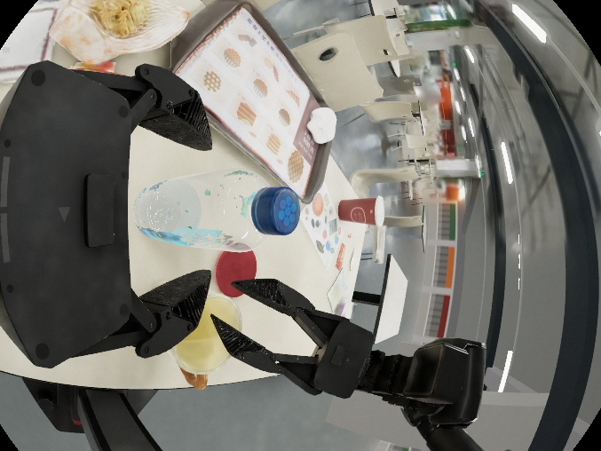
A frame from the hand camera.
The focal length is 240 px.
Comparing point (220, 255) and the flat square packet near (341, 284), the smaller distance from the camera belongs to point (220, 255).
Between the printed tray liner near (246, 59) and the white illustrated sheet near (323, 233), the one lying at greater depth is the white illustrated sheet.
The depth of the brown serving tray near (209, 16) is 26.3 centimeters.
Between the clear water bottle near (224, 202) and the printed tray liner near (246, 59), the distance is 36.6 centimeters.
